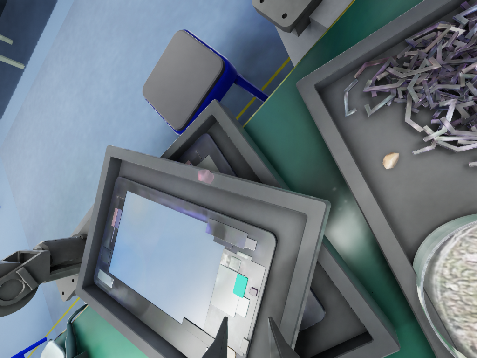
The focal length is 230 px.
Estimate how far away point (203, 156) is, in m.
0.290
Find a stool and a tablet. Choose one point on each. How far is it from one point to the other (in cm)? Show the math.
Stool: at (179, 92), depth ~ 72.9 cm
Tablet: at (188, 297), depth ~ 24.7 cm
Gap in the image plane ~ 42.7 cm
Depth gap = 72.9 - 24.7 = 48.2 cm
Distance = sqrt(gap in the image plane**2 + depth gap**2) = sqrt(42.7**2 + 48.2**2) = 64.4 cm
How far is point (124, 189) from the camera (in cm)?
30.9
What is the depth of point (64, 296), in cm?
41.0
